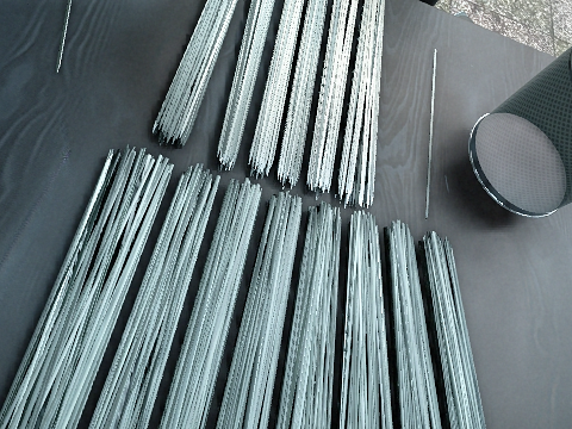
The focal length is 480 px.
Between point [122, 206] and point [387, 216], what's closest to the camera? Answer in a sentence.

For point [122, 206] versus point [387, 216], closer to the camera is point [122, 206].

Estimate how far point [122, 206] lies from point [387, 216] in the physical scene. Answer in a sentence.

Point [387, 216] and point [122, 206] are 0.298 m apart.

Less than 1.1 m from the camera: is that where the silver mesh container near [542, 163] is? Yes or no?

Yes.

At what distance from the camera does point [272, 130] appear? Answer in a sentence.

Seen from the camera, point [272, 130] lies at a depth of 0.551 m.

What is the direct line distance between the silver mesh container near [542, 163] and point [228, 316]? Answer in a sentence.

The 3D distance between the silver mesh container near [542, 163] and point [228, 316] comes to 0.360 m.

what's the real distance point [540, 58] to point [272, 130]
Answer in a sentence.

The vector from point [540, 58] to point [272, 130] has a length of 0.503 m.

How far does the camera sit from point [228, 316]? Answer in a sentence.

From the viewpoint of this photo, point [228, 316] is 0.465 m away.

